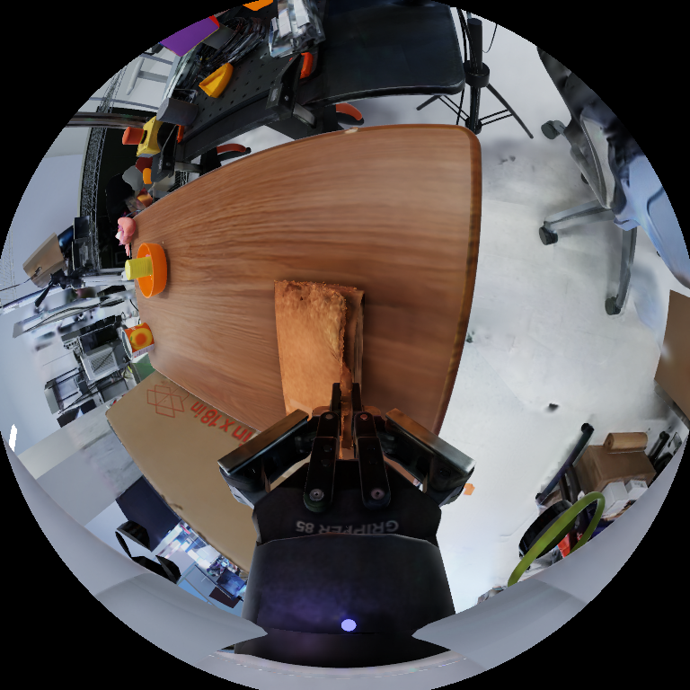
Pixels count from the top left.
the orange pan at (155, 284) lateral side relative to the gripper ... Left.
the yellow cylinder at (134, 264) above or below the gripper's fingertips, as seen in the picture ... Above.
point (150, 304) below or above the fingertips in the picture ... Above.
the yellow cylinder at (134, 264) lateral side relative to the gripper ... Left.
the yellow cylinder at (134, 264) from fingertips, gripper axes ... Left: 11.7 inches; up: 4.6 inches; forward: 4.2 inches.
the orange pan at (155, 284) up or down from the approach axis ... Up.
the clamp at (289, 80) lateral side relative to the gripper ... Left.
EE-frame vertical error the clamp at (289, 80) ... Up: 12.2 inches.
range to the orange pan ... 11.0 inches.
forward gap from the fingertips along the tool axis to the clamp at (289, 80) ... 3.4 inches.
